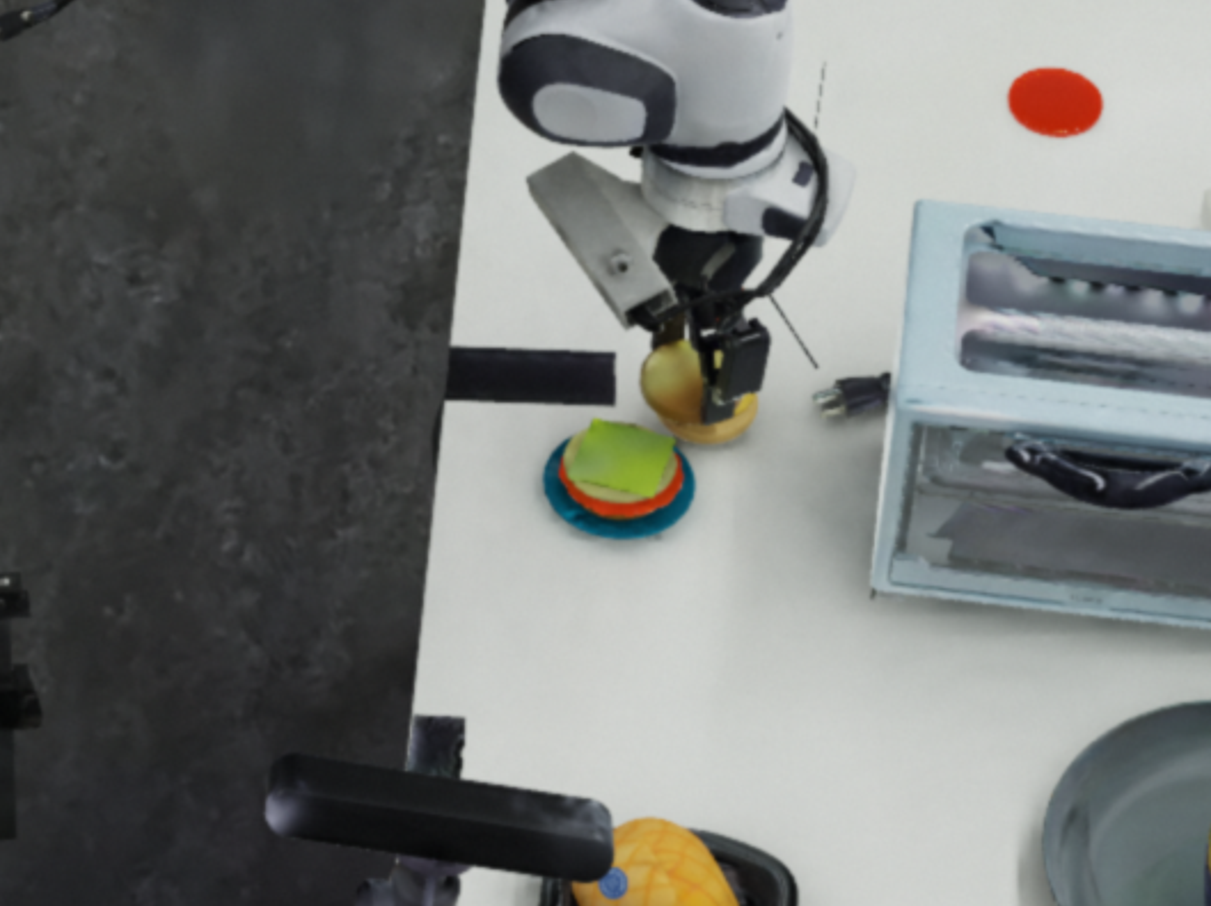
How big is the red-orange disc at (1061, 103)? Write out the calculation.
True size ≈ 6.6 cm
Opposite edges: (1009, 91), (1101, 113)
Apparent size = sqrt((1101 - 1009)^2 + (113 - 91)^2) = 95 px
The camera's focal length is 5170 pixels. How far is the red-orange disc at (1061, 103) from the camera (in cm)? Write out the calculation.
Distance = focal length * true size / apparent size = 5170 * 6.6 / 95 = 359.2 cm
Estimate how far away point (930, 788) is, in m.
3.195
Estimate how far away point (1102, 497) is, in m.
3.126
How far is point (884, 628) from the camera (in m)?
3.285
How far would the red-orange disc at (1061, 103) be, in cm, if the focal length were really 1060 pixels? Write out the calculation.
Distance = focal length * true size / apparent size = 1060 * 6.6 / 95 = 73.6 cm
